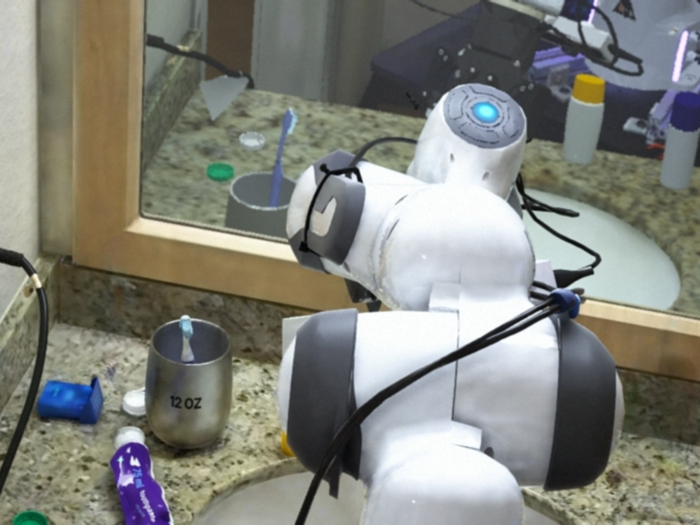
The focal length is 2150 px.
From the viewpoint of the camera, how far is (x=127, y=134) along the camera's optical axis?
2145 mm

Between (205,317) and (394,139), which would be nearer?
(394,139)

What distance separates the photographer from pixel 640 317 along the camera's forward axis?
213.6 cm

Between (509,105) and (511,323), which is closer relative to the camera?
(511,323)

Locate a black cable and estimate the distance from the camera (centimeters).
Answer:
[38, 370], 194.6 centimeters

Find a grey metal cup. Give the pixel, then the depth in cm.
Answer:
(178, 406), 208.8 cm

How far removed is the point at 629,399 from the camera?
7.174 feet

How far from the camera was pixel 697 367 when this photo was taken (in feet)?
7.043

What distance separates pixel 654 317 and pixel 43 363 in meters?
0.611

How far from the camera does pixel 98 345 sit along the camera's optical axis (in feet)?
7.434

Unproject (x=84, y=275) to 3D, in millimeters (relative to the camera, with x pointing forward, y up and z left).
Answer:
(2251, -13, 279)

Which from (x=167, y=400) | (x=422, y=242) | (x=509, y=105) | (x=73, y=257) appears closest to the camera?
(x=422, y=242)

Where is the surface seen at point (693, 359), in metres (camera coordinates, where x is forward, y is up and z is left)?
(2.143, -0.097, -0.342)

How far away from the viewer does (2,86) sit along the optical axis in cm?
203.6

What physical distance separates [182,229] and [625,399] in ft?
1.591

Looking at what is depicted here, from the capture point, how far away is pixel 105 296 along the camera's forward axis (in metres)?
2.261

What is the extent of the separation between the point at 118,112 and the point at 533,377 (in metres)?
0.906

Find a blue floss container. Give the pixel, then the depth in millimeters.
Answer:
(89, 403), 2139 millimeters

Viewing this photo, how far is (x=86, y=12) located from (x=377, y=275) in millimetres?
720

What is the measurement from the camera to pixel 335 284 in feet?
7.177
